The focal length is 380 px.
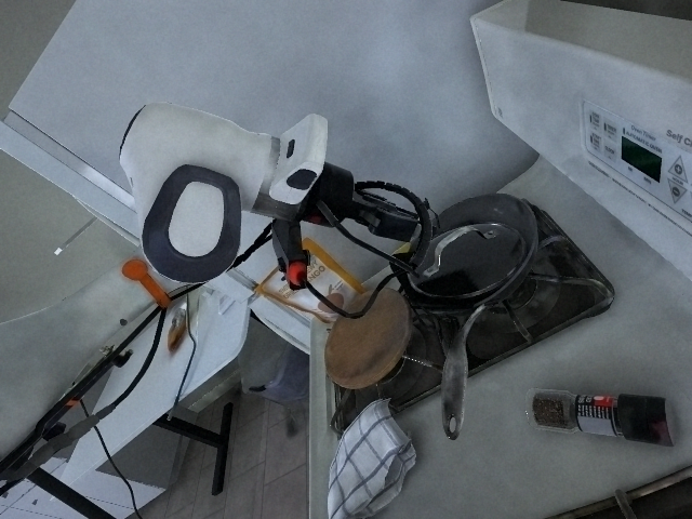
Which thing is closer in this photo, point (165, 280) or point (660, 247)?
point (660, 247)

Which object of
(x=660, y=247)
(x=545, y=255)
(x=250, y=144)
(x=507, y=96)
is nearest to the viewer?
(x=660, y=247)

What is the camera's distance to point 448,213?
62.5 centimetres

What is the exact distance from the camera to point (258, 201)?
0.404 m

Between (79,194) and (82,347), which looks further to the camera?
(79,194)

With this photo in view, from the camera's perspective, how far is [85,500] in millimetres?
817

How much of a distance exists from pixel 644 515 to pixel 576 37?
1.364ft

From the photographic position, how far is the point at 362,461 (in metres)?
0.488

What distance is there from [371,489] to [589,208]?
471 millimetres

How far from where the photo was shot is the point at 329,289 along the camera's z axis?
2.316 feet

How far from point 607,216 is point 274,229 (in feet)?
1.427

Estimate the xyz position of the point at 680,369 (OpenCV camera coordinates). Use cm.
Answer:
(32.2, 10.6, 36.9)

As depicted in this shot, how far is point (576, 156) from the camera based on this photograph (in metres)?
0.382

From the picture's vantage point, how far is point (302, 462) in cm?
187.8

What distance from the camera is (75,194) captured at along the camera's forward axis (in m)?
0.657

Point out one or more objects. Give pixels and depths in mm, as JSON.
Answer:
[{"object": "spice jar", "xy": [555, 410], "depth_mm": 383}, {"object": "grate", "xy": [604, 288], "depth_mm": 440}, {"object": "white checkered towel", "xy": [368, 480], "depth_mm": 478}, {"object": "round brown trivet", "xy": [372, 344], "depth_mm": 608}, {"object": "freezer door", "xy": [31, 143], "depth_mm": 601}, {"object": "black frying pan", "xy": [451, 383], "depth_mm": 398}]

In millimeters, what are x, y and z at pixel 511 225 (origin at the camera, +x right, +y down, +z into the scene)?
(242, -50, 559)

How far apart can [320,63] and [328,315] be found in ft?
1.441
